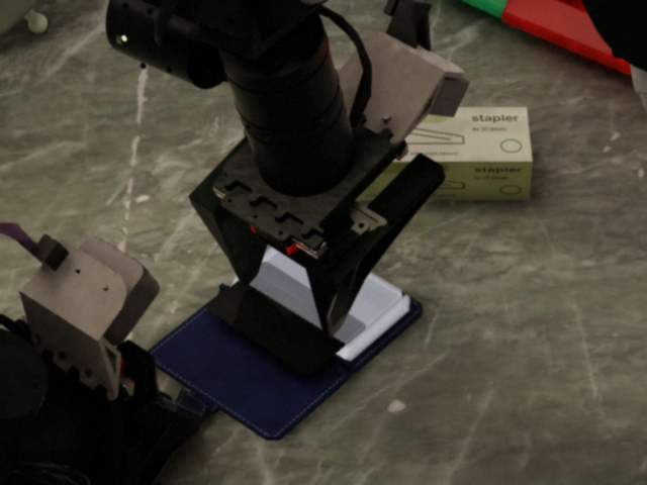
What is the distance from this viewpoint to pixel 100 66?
1.373m

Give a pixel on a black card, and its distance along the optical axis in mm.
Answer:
[308, 355], 1146 mm

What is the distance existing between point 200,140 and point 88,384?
34.1 centimetres

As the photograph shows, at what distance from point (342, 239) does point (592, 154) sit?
27.9 centimetres

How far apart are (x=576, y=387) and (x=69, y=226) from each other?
0.346m

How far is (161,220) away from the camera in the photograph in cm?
125.5

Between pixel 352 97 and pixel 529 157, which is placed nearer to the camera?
pixel 352 97

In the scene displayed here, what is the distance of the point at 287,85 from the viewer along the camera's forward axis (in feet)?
3.308

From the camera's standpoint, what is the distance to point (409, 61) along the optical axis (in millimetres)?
1113

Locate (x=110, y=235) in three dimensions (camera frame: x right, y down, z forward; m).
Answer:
(-0.137, -0.004, 1.245)

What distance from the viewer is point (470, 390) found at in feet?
3.754

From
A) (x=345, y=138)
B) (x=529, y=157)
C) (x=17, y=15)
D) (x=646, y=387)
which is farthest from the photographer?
(x=17, y=15)

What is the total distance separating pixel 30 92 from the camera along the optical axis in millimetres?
1352

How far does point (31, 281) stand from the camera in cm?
98.9

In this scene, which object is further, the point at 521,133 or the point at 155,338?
the point at 521,133

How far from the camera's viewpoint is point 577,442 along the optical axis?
3.656ft

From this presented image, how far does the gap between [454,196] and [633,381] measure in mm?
188

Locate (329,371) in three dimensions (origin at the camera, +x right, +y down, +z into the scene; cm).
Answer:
(0.3, 7.7, 115.2)
